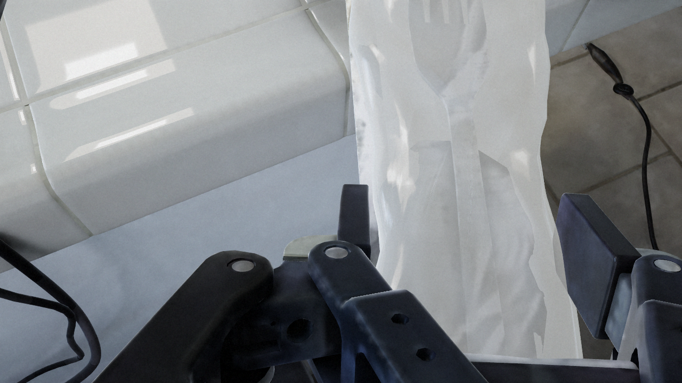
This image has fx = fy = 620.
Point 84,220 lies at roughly 0.319m from the camera.
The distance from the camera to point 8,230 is 0.297m.
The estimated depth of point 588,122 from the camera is 1.414m.
